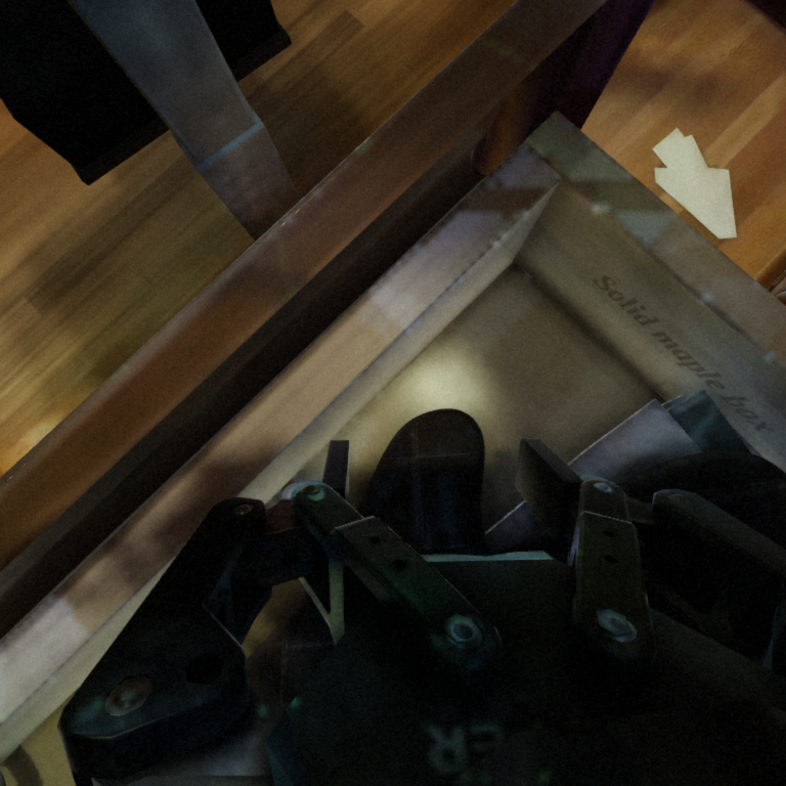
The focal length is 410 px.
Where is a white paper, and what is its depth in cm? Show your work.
Position in the image: (702, 186)
Edge pixels: (658, 143), (733, 216)
Size in pixels = √((733 − 658)² + (216 − 143)²) = 105 px
Physical size ≈ 21.0 cm
Depth = focal length × physical size ÷ size in pixels = 410 × 21.0 ÷ 105 = 82.0 cm
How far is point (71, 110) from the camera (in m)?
0.463
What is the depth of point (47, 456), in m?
0.097
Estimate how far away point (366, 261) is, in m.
0.163
